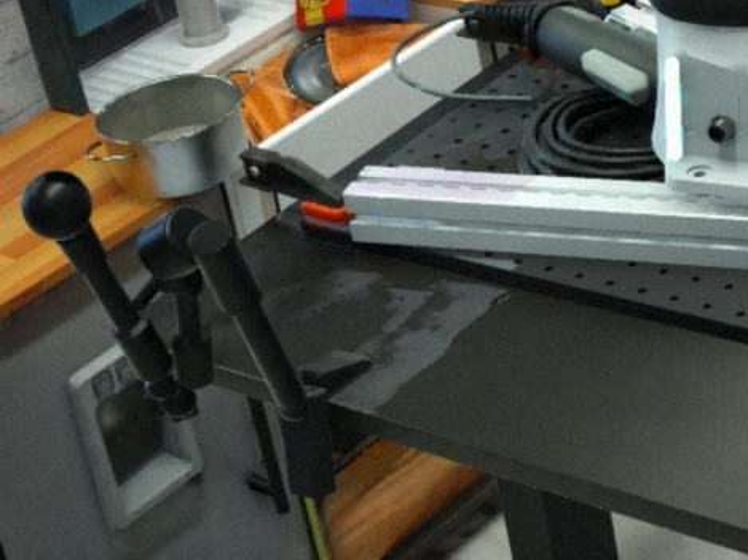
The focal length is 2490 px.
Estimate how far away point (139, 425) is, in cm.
225.0
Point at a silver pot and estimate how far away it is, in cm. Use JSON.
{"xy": [198, 115], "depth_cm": 224.3}
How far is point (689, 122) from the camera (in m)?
1.614
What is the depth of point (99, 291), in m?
1.509
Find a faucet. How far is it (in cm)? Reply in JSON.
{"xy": [190, 3], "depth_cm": 240.7}
